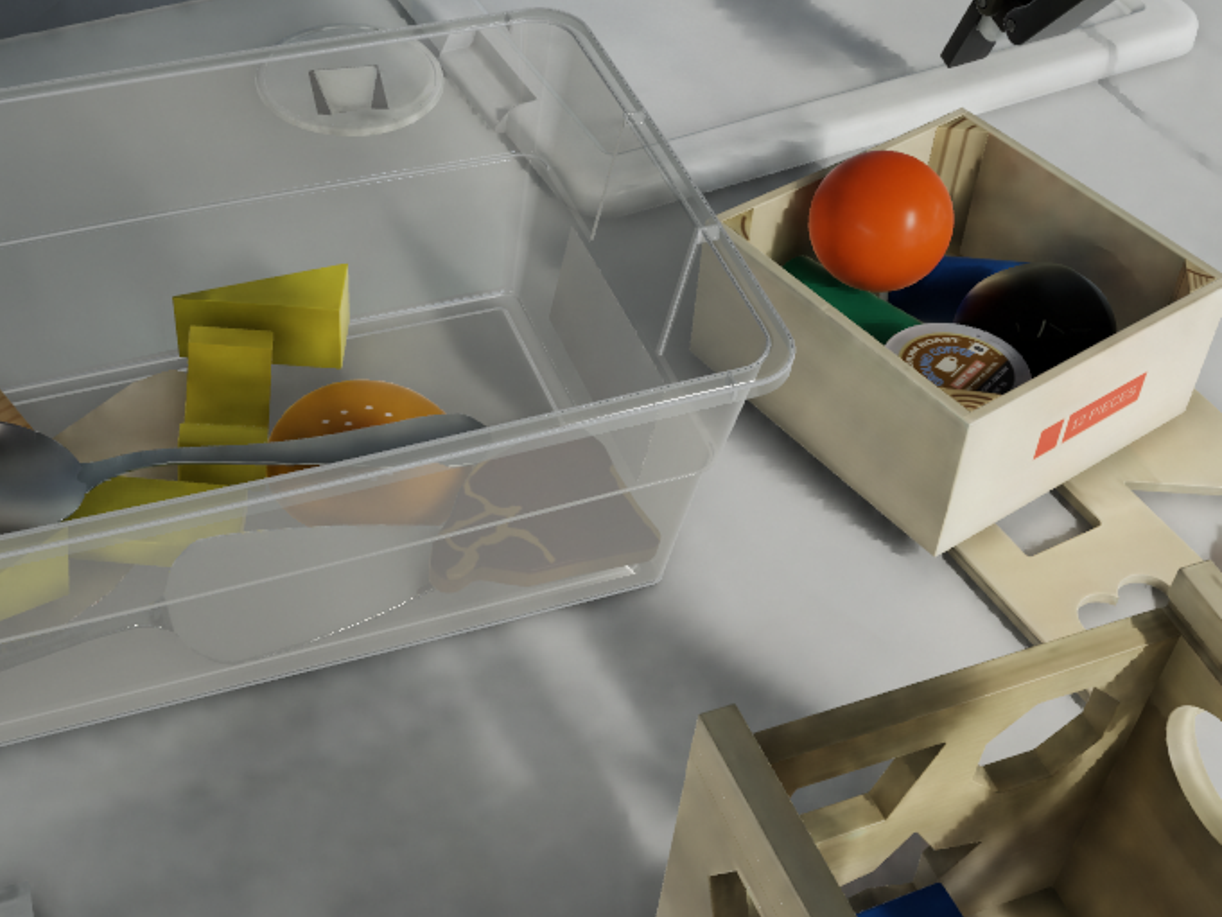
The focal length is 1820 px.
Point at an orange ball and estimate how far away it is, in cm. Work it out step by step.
Location: (880, 212)
Edges: (809, 221), (952, 221)
Size in the image = 952 - 809 = 143 px
True size ≈ 5.1 cm
Depth = focal length · true size / size in the image = 1820 · 5.1 / 143 = 64.9 cm
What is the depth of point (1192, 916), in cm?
47.4
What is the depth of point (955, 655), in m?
0.60
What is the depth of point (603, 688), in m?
0.59
